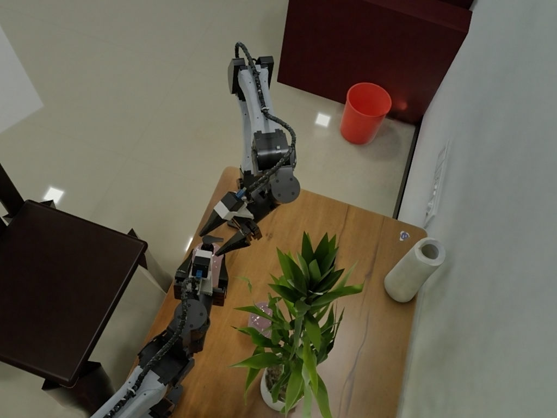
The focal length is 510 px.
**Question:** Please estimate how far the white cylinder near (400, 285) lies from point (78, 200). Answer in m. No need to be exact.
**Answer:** Around 1.5m.

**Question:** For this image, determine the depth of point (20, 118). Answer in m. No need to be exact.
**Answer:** Around 2.3m.

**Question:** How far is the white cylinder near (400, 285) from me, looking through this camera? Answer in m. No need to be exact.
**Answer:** Around 1.3m.

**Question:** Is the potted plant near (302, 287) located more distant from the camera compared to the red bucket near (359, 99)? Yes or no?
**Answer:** No.

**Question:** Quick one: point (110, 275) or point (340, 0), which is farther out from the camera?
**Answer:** Point (340, 0).

